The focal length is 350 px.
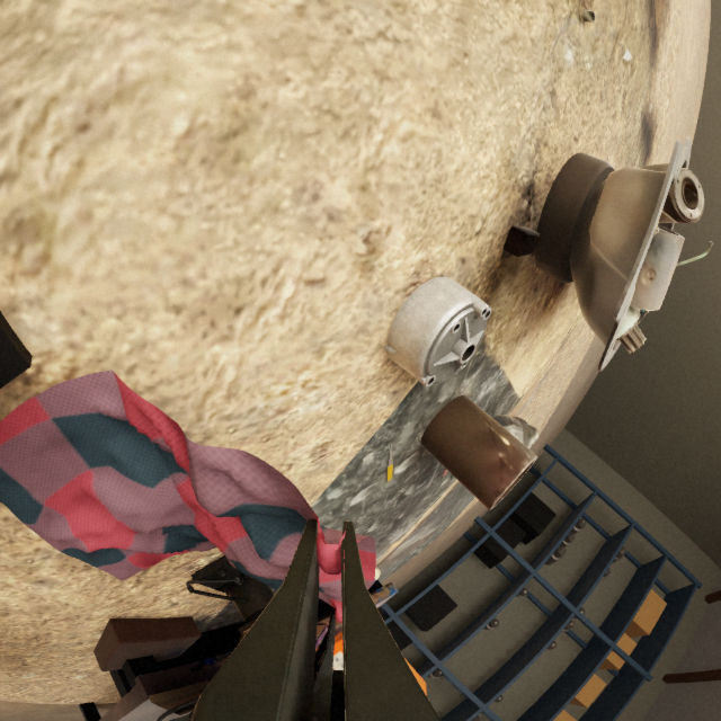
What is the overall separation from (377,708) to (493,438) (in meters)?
0.474

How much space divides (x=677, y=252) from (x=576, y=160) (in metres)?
0.177

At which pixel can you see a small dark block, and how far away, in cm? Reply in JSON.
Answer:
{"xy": [514, 243], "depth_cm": 36.0}

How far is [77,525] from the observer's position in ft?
0.654

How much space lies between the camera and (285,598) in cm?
8.0

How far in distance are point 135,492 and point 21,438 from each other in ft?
0.305

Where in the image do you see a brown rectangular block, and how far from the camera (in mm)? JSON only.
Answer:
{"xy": [159, 643], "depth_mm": 351}

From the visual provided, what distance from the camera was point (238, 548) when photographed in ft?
0.723

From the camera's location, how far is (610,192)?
259 millimetres

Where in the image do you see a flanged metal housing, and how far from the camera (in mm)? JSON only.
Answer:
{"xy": [575, 227], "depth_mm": 366}

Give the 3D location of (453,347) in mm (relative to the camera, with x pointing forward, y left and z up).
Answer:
(322, -86, 12)

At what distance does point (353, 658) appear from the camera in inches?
2.50

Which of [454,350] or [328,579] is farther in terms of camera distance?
[454,350]

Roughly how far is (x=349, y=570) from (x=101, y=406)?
0.169m

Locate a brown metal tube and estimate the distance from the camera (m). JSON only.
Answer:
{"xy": [479, 439], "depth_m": 0.486}

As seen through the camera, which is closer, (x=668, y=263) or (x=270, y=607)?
(x=270, y=607)

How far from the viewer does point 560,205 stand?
0.365 meters

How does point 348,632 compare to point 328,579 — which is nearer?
point 348,632

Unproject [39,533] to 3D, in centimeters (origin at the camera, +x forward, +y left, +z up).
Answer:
(17.7, 25.7, -13.9)

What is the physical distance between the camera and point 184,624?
41.3 cm

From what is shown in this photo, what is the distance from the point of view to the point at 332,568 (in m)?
0.100
